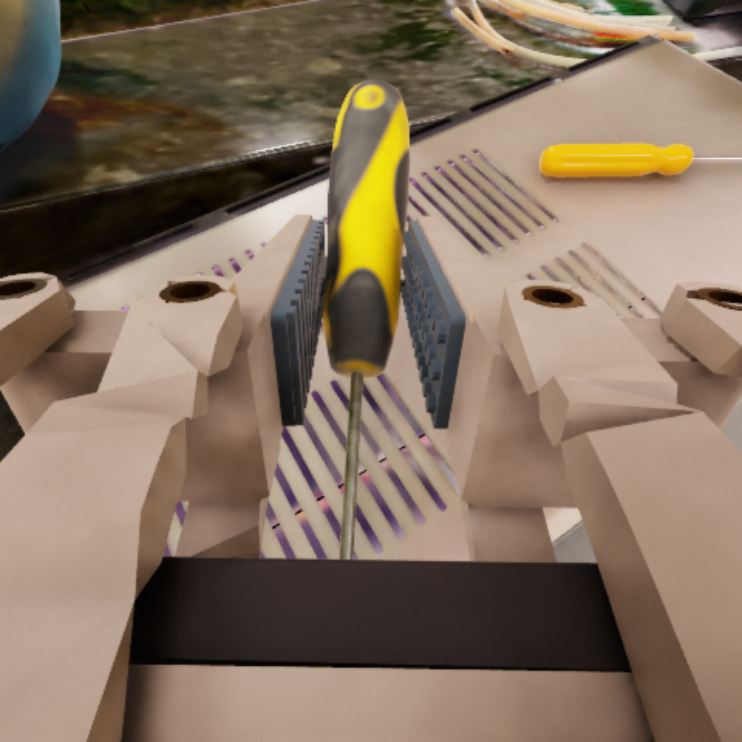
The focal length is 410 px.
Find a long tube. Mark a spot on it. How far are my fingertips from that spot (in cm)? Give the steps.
Where the fingertips would meet: at (363, 260), depth ~ 10.1 cm
Long tube: at (602, 27), depth ~ 35.2 cm
Forward = object depth - fingertip depth = 35.2 - 10.1 = 25.1 cm
Right of the fingertips ~ 21.0 cm
Down from the fingertips ~ -26.9 cm
Total distance = sqrt(forward**2 + right**2 + down**2) = sqrt(25.1**2 + 21.0**2 + (-26.9)**2) = 42.4 cm
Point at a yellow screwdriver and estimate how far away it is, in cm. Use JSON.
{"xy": [629, 156], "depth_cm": 18.3}
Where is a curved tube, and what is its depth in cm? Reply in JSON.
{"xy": [583, 34], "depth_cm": 35.9}
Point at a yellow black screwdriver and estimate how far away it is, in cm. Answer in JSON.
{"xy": [354, 263], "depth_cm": 9.6}
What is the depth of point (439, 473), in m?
0.132
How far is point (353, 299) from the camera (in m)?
0.094
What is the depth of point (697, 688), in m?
0.014
